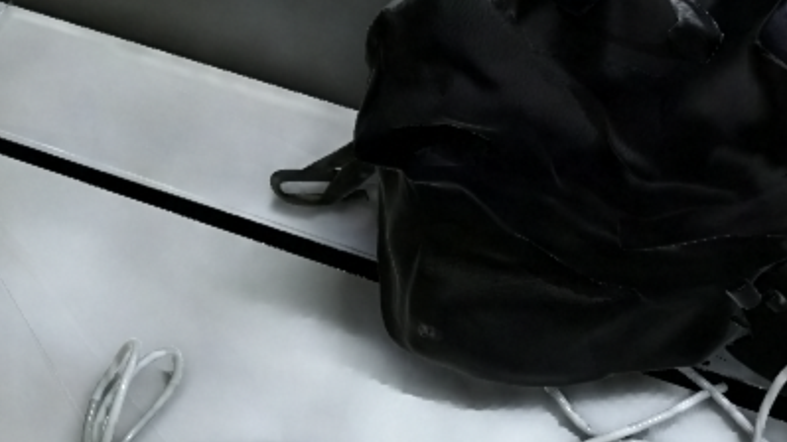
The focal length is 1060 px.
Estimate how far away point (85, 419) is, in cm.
91.1
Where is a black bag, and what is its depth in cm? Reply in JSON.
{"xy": [642, 135], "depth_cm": 72.6}
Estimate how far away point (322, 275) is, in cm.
100.7
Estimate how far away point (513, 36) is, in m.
0.72
